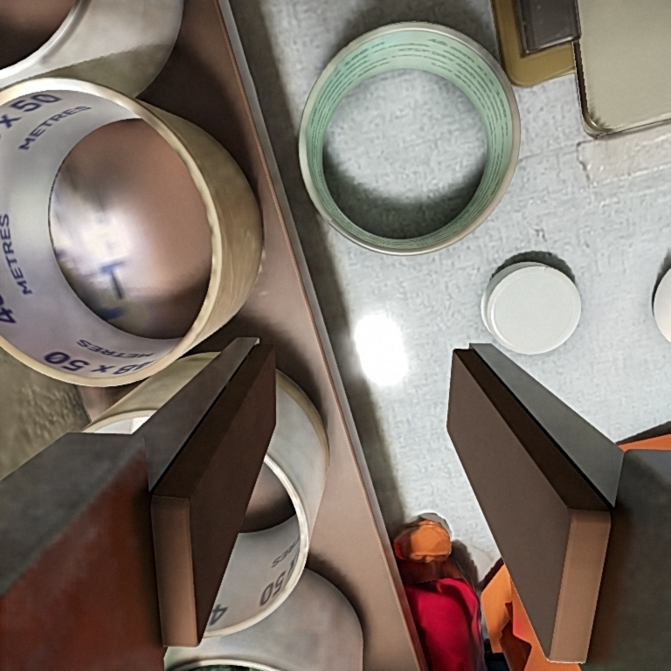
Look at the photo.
**Question:** What's the minimum gripper opening that fits around the tape core @ [481, 78]? In centimetres, please.
**Answer:** Close to 8.0 cm.

**Question:** From where this photo was taken, how far away is the brown tape core @ [51, 347]? In centimetres, please.
**Answer:** About 15.4 cm from the camera.

**Question:** The tape core @ [481, 78] is how far from the camera? In centimetres, please.
**Answer:** Close to 18.4 cm.

